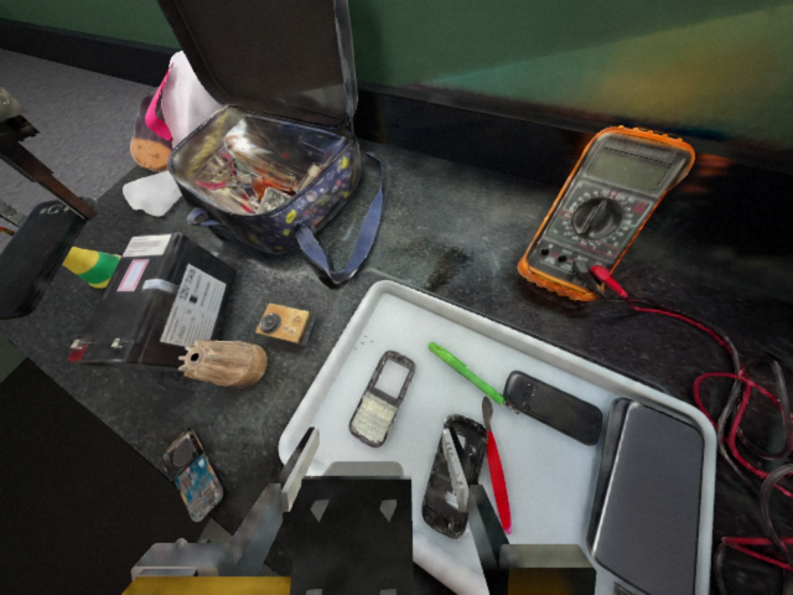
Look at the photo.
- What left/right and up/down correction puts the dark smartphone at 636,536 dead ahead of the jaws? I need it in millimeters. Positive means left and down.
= (-213, 116)
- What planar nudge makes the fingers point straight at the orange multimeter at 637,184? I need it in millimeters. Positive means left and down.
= (-261, -197)
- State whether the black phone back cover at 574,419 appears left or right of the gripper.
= right
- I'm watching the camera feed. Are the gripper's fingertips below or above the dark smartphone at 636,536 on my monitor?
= above
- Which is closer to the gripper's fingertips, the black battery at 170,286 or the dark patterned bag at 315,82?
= black battery
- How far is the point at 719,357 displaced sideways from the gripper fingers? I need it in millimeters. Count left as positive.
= -373
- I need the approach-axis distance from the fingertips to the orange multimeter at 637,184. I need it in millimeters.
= 114
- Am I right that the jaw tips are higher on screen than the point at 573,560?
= yes
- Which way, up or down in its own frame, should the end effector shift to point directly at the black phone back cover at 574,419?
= down
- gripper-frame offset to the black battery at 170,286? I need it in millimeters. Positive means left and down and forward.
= (247, -89, 125)
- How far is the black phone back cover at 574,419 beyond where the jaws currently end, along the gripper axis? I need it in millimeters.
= 89
